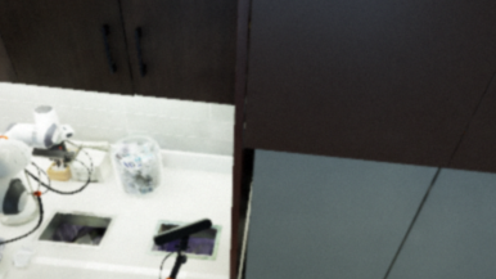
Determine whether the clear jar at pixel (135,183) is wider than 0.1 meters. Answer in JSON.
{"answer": true}
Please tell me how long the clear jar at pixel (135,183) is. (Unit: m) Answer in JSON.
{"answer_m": 0.30}
